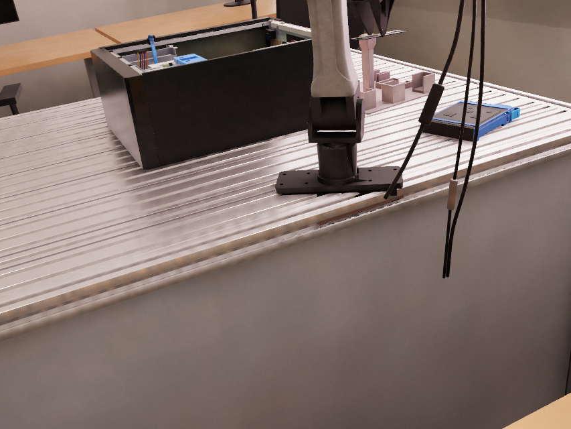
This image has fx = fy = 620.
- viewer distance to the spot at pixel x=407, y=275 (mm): 1066
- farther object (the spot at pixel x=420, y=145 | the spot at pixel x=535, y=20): spot at pixel x=535, y=20
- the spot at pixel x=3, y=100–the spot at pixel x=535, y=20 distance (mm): 2248
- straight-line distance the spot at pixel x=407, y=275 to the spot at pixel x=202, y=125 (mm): 464
